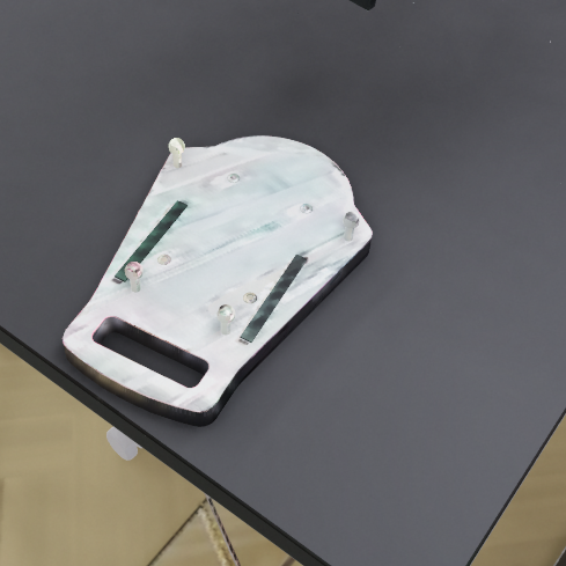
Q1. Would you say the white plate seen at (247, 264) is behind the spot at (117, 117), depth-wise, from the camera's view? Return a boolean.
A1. False

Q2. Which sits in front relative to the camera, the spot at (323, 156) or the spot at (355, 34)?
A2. spot at (323, 156)

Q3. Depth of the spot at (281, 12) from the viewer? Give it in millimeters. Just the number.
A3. 961

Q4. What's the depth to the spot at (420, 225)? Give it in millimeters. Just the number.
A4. 792

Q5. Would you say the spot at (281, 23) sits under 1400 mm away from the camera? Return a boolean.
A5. True

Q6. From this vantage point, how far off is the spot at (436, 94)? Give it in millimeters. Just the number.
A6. 896

